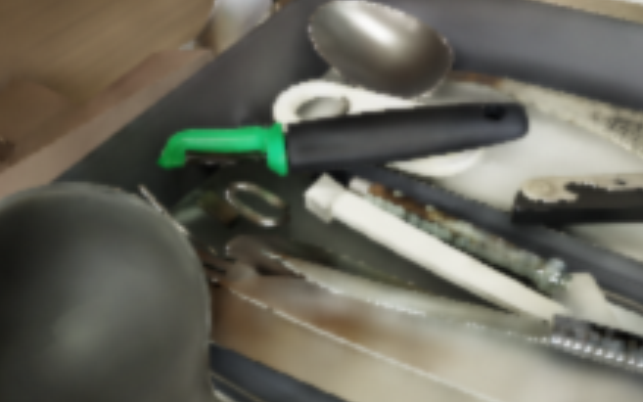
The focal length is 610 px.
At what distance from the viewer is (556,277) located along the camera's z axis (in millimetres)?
216

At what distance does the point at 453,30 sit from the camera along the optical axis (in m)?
0.341

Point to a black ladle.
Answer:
(27, 283)

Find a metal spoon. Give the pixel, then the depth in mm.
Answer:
(424,57), 346 mm

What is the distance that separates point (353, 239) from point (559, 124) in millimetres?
126

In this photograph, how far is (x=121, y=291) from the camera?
21.7 centimetres

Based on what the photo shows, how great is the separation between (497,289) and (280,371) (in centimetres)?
8.6

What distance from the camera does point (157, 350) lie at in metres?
0.213

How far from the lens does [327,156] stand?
0.273 meters

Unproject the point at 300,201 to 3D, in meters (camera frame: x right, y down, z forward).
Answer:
(-0.008, 0.002, 0.278)

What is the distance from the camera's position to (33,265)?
8.01 inches

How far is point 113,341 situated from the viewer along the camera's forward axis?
0.214 m

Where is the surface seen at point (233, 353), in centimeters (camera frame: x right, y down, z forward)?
(-3.1, 5.6, 21.4)

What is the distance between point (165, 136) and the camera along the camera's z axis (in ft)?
0.934
